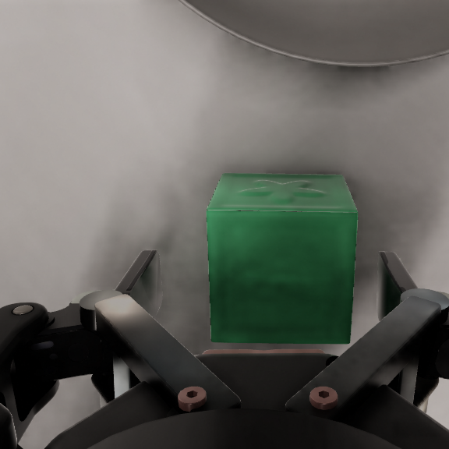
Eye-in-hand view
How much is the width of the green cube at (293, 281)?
Roughly 5 centimeters.
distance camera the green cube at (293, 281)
That's 19 centimeters.
